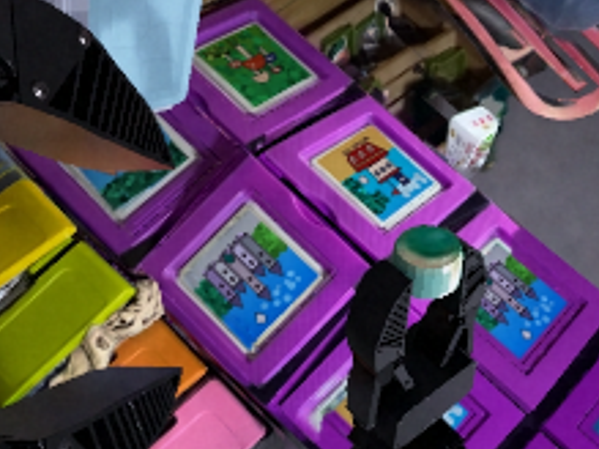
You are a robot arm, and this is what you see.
Along the viewing direction, how far away is the green drawer near (47, 318)? Answer: 42.8 inches.
How much distance separates the camera from pixel (242, 324)? Answer: 43.5 inches.
Depth of pixel (321, 302) from the viewer? Answer: 42.2 inches.
Distance of pixel (17, 4) from the lens? Answer: 4.9 inches.
Please report the distance between the lens and pixel (228, 69). Answer: 55.4 inches.
36 inches — is pixel (168, 277) closer than that to the camera? Answer: No.
Camera distance of pixel (274, 67)? Answer: 56.3 inches.
